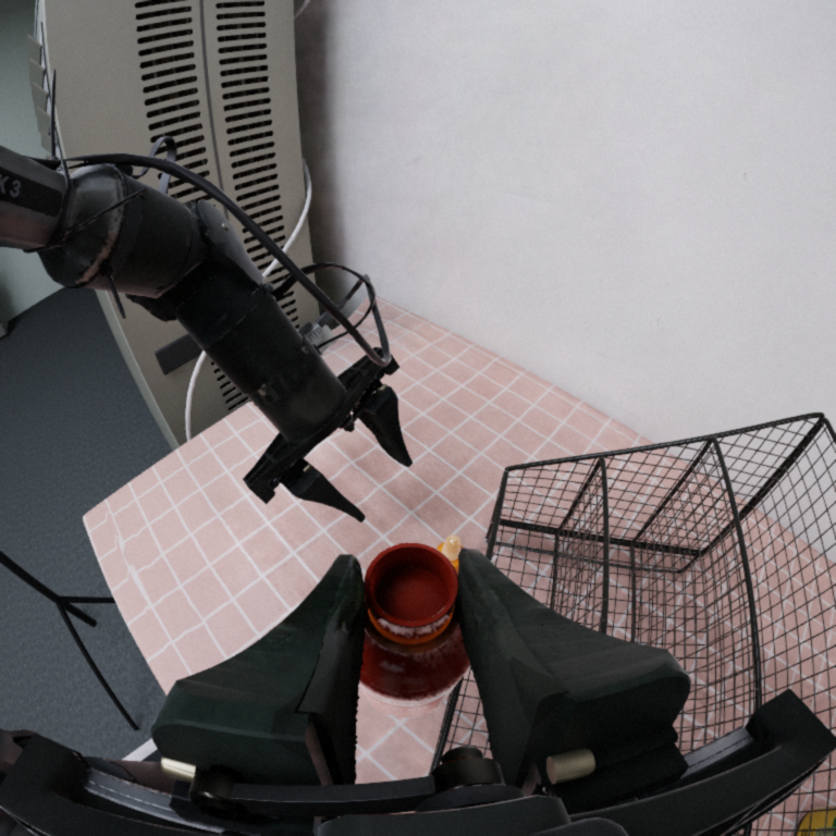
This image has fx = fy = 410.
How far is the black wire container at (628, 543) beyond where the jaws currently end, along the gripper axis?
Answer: Approx. 0.196 m
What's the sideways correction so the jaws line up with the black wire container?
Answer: 0.215 m right
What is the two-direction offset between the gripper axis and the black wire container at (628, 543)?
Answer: 0.215 m right and 0.124 m down
